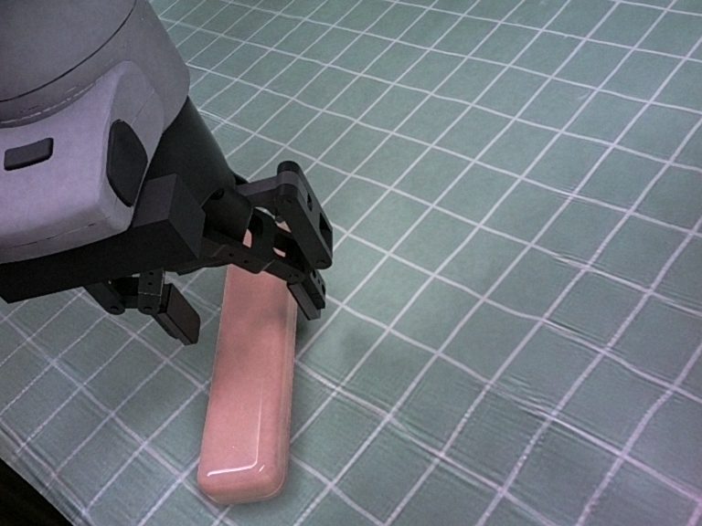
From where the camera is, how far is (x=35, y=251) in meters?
0.29

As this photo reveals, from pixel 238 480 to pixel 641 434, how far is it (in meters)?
0.20

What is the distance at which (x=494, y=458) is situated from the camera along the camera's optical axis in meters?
0.39

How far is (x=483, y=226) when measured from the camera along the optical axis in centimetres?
50.1

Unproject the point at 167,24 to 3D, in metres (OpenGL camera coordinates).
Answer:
(-0.194, 0.254, -0.829)

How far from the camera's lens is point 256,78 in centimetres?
70.2

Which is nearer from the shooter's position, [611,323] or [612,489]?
[612,489]

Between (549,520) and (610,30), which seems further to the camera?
(610,30)

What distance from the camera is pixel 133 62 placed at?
0.31 meters

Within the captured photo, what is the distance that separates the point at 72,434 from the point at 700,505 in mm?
362

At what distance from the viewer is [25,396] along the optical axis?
530mm

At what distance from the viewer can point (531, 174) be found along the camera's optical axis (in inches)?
20.37

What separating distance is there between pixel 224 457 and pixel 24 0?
0.25 metres

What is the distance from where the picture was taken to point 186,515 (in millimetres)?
428

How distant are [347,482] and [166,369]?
0.16 m

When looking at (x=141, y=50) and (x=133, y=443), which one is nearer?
(x=141, y=50)

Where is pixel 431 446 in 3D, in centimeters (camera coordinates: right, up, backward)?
(4.3, -9.7, -41.2)
